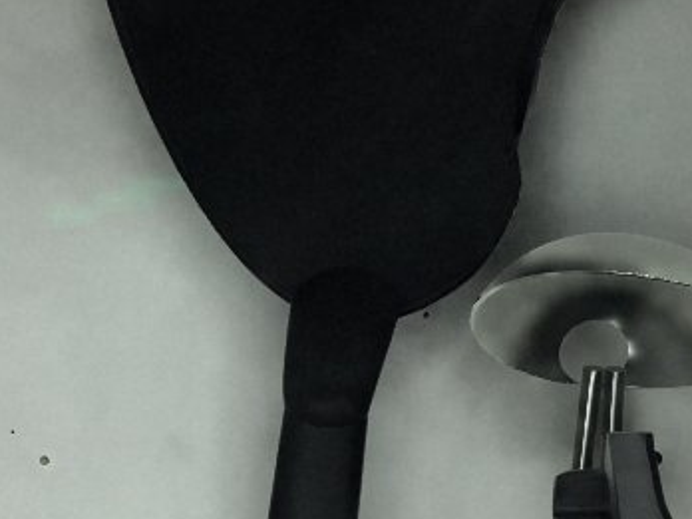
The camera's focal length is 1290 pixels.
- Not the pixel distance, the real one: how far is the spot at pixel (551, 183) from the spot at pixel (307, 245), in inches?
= 1.3
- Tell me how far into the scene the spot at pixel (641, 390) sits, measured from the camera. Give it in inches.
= 6.6
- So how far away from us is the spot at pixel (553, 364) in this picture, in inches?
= 6.6
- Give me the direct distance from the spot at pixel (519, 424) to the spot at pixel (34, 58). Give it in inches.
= 3.1
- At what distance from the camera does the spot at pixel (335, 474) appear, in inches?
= 5.8
